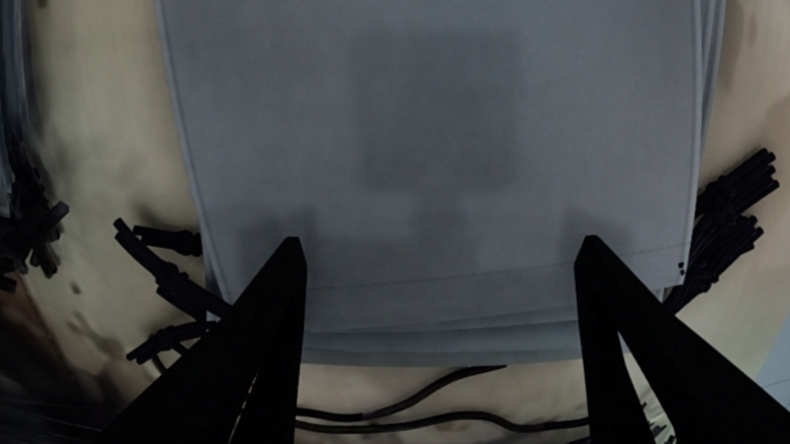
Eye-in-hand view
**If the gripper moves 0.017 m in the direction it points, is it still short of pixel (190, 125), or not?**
yep

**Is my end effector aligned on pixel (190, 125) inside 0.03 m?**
nope

